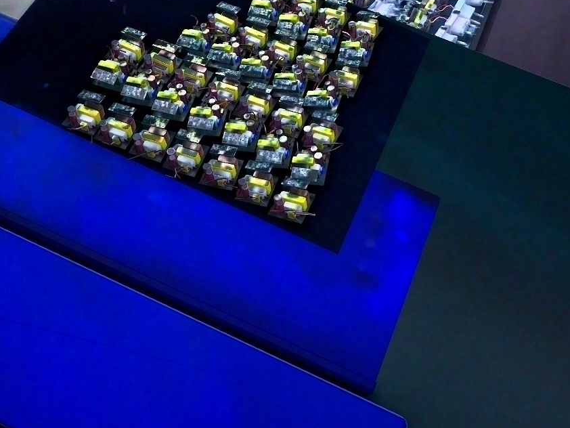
* **sensor-to-point at column 173, row 272 distance (inches):** 27
* **point-to-point distance the point at column 428, row 297–the point at column 320, row 3 (inches):** 18
* **the point at column 428, row 297 range from camera (inches):** 28
* **true distance the point at column 271, row 322 to the point at column 449, row 328 (inches):** 8
* **lens-to-point at column 320, row 3 distance (inches):** 35
* **the point at column 449, row 328 depth value (inches):** 27
* **the point at column 397, row 202 / the point at column 181, row 309 distance (inches):** 11
* **the point at column 397, row 202 z distance from camera (inches):** 30
